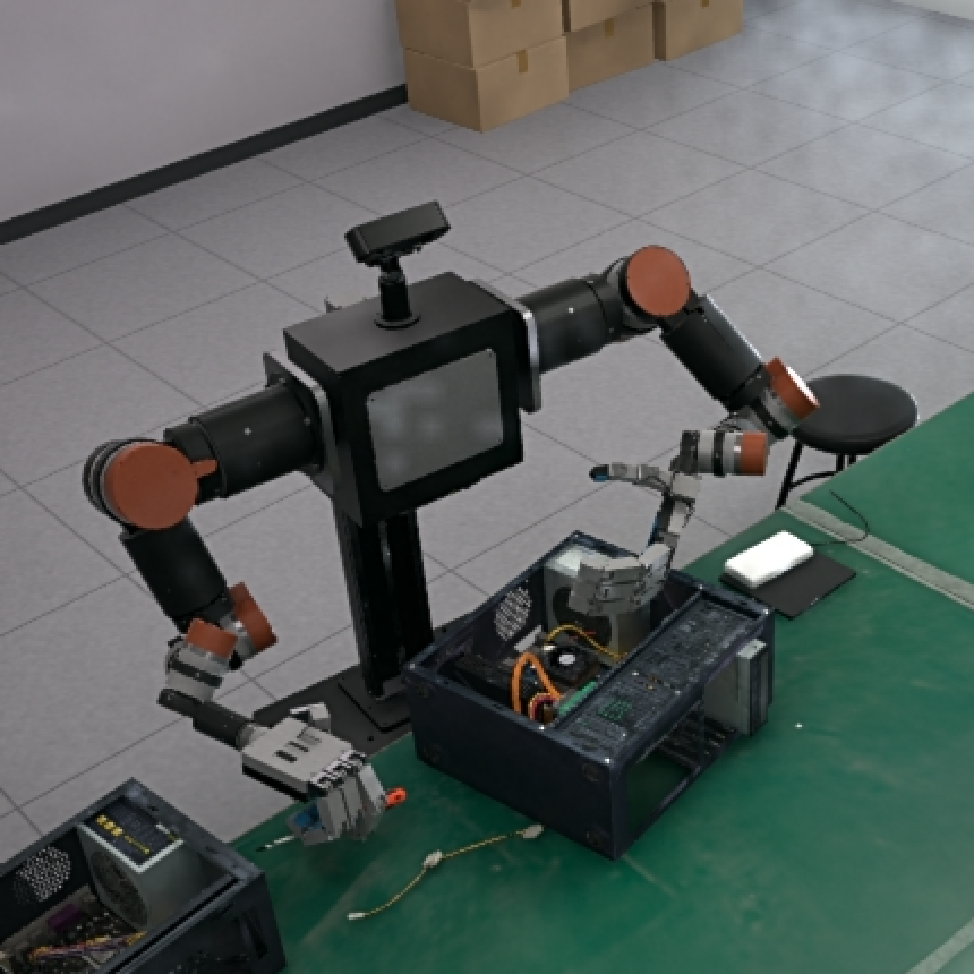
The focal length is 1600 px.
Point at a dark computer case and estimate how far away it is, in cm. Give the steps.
Position in the image: (535, 755)
Opposite edges: (466, 616), (724, 751)
Size in the image = sqrt((724 - 466)^2 + (751 - 616)^2) = 291 px
Physical size ≈ 43.6 cm
Depth = focal length * physical size / size in the image = 1600 * 43.6 / 291 = 239.7 cm
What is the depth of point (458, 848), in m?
2.261
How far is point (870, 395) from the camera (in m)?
3.771
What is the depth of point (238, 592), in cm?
250.1
